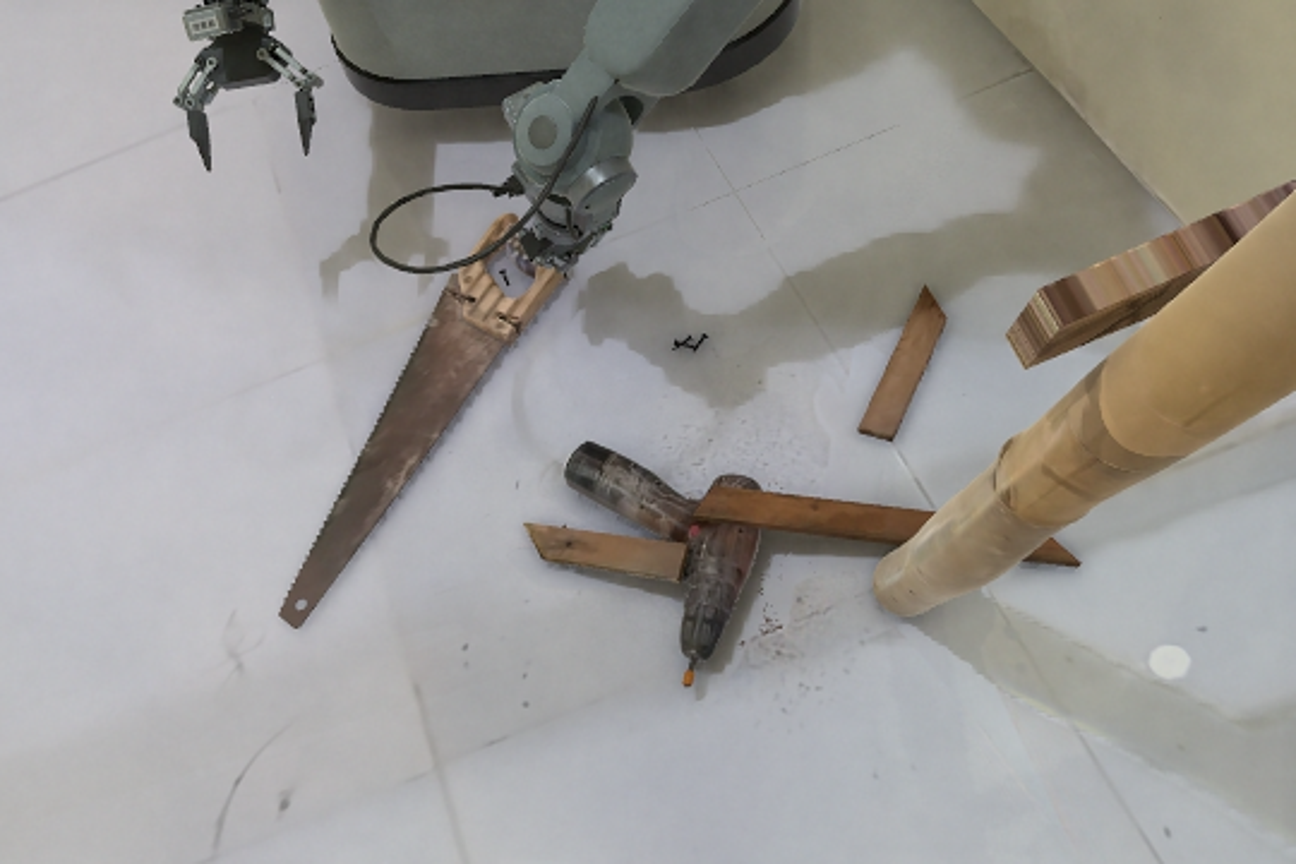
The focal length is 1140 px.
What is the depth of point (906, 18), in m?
1.39
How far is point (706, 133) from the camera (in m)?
1.36
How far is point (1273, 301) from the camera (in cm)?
38.9
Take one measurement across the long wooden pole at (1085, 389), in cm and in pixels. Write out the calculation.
Real size ≈ 10.4 cm
Opposite edges: (1029, 300), (1142, 479)
Apparent size = √((1142 − 1029)² + (479 − 300)²) = 212 px
